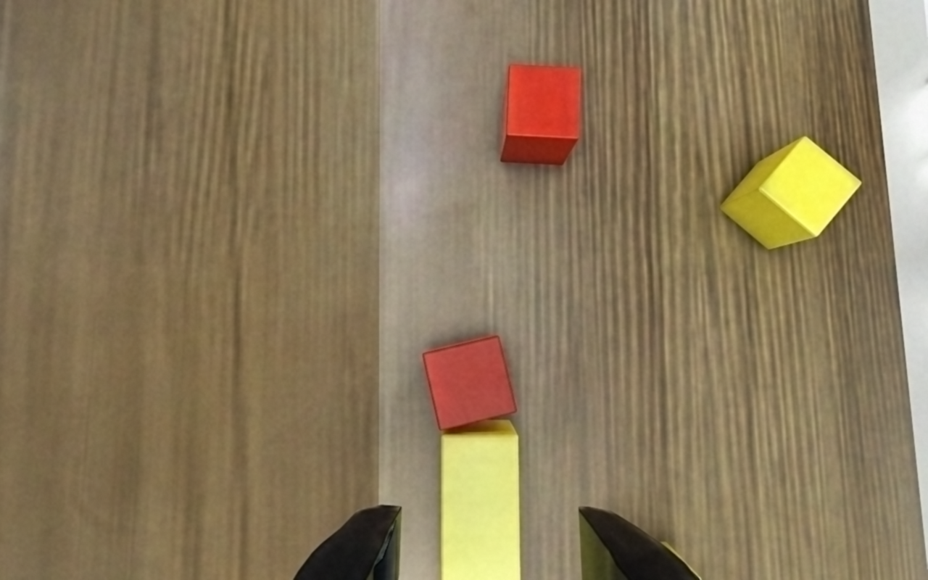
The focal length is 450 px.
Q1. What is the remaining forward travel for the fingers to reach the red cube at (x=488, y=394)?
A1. 24 mm

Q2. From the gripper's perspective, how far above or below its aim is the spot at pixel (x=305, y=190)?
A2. 127 mm up

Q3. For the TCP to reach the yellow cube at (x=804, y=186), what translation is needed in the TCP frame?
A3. 123 mm to the right; 119 mm up; 25 mm forward

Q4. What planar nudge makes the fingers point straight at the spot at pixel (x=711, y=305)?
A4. 101 mm to the right; 75 mm up

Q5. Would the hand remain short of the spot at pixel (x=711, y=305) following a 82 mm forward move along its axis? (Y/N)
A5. N

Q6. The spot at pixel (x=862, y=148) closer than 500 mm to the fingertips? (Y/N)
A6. Y

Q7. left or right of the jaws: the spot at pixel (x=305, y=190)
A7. Left

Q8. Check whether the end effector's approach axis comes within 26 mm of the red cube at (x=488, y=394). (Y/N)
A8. N

